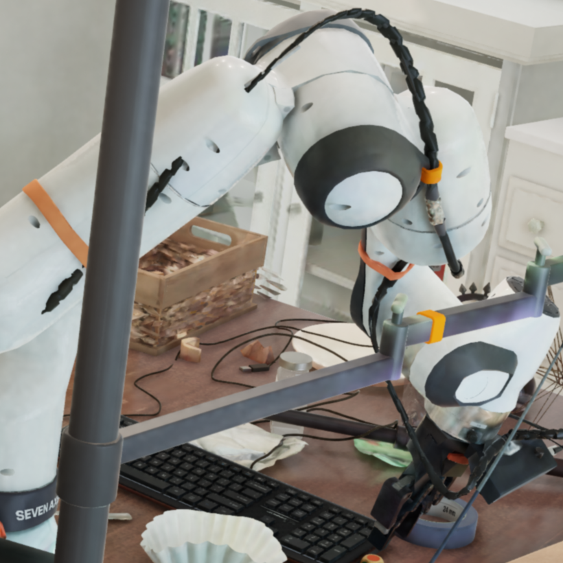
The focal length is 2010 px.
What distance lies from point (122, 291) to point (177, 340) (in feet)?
5.244

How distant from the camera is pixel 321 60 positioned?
175.3 centimetres

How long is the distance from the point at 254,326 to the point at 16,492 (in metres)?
1.213

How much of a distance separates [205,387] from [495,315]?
1.099 metres

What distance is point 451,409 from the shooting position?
2.143 m

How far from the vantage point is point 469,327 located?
1.698m

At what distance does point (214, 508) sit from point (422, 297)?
45.1cm

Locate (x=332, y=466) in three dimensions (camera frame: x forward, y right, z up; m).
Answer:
(2.577, 0.065, -0.238)

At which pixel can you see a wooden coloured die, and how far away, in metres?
(368, 562), 2.282 metres

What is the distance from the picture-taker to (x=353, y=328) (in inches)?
118.54

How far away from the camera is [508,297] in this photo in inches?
68.83

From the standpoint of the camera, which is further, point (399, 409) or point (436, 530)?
point (436, 530)

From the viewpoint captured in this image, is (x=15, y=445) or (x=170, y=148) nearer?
(x=170, y=148)

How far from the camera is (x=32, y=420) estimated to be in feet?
6.024

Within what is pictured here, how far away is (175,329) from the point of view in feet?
9.532

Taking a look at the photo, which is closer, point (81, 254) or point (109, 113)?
point (109, 113)

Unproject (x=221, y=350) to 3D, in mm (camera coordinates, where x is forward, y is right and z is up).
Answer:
(2923, -88, -101)

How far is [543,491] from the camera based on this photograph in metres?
2.592

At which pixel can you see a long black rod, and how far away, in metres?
(354, 429), 2.588 metres
